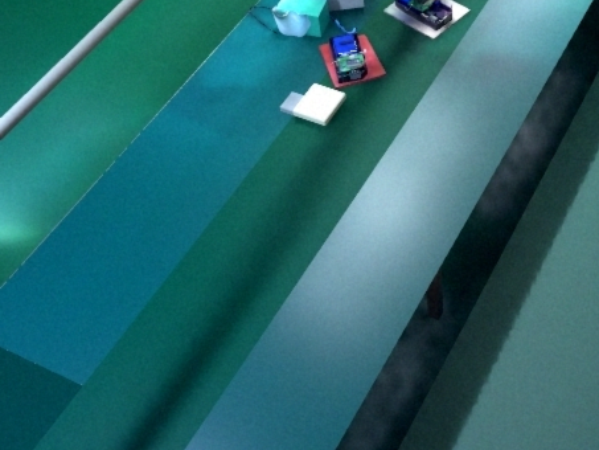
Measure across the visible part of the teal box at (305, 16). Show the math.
Actual size ≈ 20.2 cm
Opposite edges: (272, 12), (330, 19)
Apparent size = √((330 − 272)² + (19 − 12)²) = 58 px
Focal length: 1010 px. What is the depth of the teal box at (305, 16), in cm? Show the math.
Distance = focal length × actual size ÷ apparent size = 1010 × 20.2 ÷ 58 = 351.8 cm
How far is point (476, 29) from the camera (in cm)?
343.9
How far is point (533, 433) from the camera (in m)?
2.77
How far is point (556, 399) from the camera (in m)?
2.84
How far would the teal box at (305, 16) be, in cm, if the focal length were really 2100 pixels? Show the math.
Distance = focal length × actual size ÷ apparent size = 2100 × 20.2 ÷ 58 = 731.4 cm
